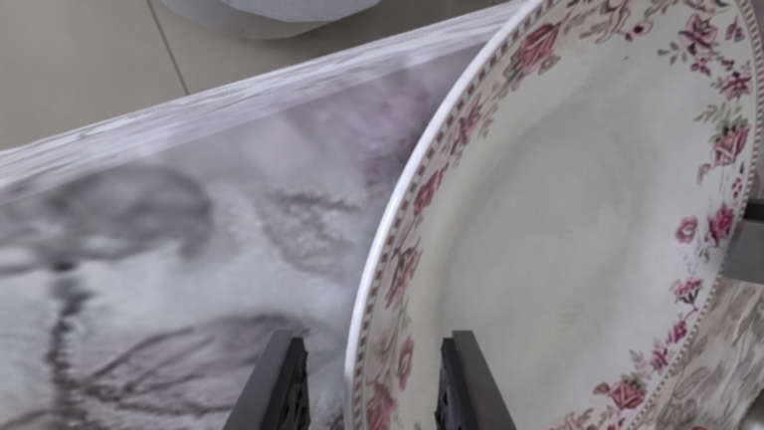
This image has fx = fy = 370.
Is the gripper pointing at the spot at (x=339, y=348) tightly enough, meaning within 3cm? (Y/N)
Y
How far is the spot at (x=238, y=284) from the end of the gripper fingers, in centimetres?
I estimate 4cm.
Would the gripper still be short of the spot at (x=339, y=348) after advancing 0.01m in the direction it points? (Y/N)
Y
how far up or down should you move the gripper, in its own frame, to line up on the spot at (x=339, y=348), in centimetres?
Move 1cm down.
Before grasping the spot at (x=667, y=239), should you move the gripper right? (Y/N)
Y
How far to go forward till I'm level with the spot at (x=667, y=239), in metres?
About 0.08m along the axis.
